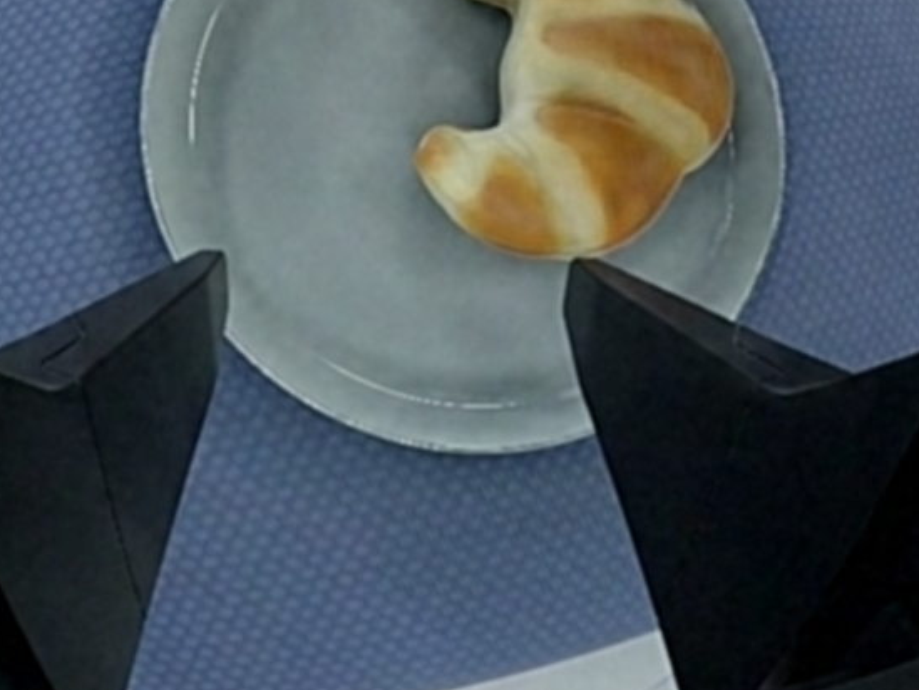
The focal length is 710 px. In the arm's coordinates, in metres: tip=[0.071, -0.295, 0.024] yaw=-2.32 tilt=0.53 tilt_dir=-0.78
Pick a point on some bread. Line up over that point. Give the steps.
Bread: at (571, 144)
Going straight down, the gripper lands at: (373, 298)
Gap right in the image ≈ 0.046 m
Gap up in the image ≈ 0.037 m
Image right, in the arm's axes = (cos(yaw), sin(yaw)) = (cos(-2.32), sin(-2.32)) = (-0.681, -0.732)
Image up, in the arm's axes = (-sin(yaw), cos(yaw)) = (0.732, -0.681)
Move = gap right × image right + gap up × image up = 0.046 × (-0.681, -0.732) + 0.037 × (0.732, -0.681) = (-0.004, -0.059) m
New position = tip + move = (0.071, -0.295) + (-0.004, -0.059) = (0.067, -0.354) m
Distance to move = √((-0.004)² + (-0.059)²) = 0.059 m
Lined up before moving (within 0.02 m)? 0.059 ≥ 0.02, so no
